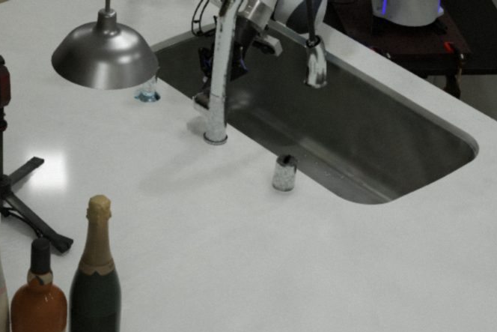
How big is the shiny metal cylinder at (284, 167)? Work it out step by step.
Real span ≈ 7.4 cm
Edges: (282, 191), (286, 154)
Span in the image = sqrt((286 - 282)^2 + (191 - 154)^2) = 37 px
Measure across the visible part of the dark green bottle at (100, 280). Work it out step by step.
Real span ≈ 7.7 cm
Edges: (71, 280), (120, 281)
Span in the image = sqrt((120 - 71)^2 + (281 - 280)^2) = 49 px
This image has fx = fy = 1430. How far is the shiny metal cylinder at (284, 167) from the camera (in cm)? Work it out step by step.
Depth = focal length * real span / span in the image = 1430 * 7.4 / 37 = 286.0 cm
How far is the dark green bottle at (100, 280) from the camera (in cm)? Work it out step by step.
Depth = focal length * real span / span in the image = 1430 * 7.7 / 49 = 224.7 cm
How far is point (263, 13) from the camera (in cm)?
303.6
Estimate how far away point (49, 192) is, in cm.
275.0
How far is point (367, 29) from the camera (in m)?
3.690
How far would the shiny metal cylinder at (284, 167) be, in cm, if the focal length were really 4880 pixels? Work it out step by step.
Depth = focal length * real span / span in the image = 4880 * 7.4 / 37 = 976.0 cm
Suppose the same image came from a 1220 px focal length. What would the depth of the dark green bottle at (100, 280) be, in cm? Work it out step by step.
Depth = focal length * real span / span in the image = 1220 * 7.7 / 49 = 191.7 cm
